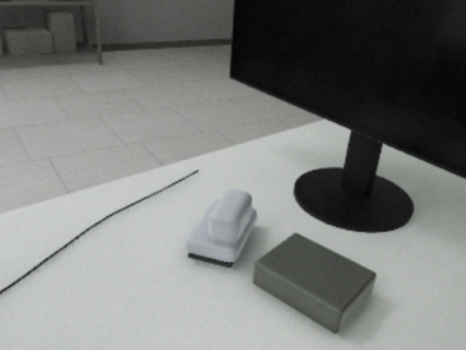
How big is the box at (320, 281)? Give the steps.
Physical size ~ 12.4 cm
Edge pixels: (269, 250), (360, 306)
Size in pixels = sqrt((360 - 269)**2 + (306 - 250)**2) = 107 px
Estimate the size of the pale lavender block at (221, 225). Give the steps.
Physical size ~ 10.4 cm
Edge pixels: (204, 261), (240, 190)
Size in pixels = sqrt((240 - 204)**2 + (261 - 190)**2) = 80 px
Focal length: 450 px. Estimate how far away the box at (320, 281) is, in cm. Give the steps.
Depth = focal length * physical size / size in pixels = 450 * 12.4 / 107 = 52.1 cm
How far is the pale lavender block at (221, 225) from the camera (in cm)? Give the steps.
Depth = focal length * physical size / size in pixels = 450 * 10.4 / 80 = 58.5 cm
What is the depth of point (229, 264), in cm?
56.8
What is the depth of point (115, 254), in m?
0.578
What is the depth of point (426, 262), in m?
0.614
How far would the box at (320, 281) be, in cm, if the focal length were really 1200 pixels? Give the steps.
Depth = focal length * physical size / size in pixels = 1200 * 12.4 / 107 = 139.1 cm
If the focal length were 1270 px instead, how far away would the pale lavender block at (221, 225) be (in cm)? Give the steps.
Depth = focal length * physical size / size in pixels = 1270 * 10.4 / 80 = 165.1 cm
